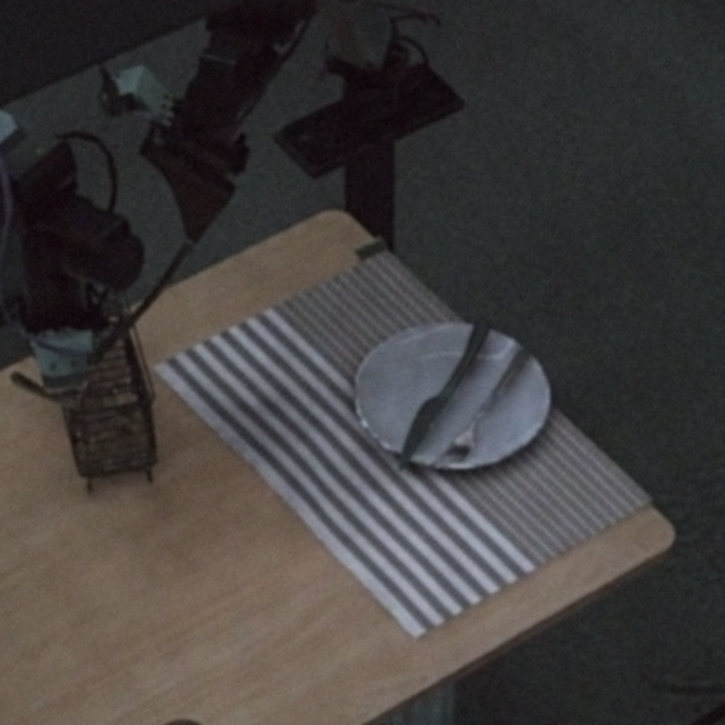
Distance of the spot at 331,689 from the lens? Roughly 3.13 m
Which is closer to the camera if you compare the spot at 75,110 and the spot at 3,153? The spot at 3,153
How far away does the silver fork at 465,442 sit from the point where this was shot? Roughly 3.33 m
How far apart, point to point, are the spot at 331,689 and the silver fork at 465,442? Roughly 0.34 m
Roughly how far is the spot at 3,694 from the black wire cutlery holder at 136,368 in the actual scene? Roughly 0.38 m
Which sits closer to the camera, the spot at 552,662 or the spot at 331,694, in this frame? The spot at 331,694
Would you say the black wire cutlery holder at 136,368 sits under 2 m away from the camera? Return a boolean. False
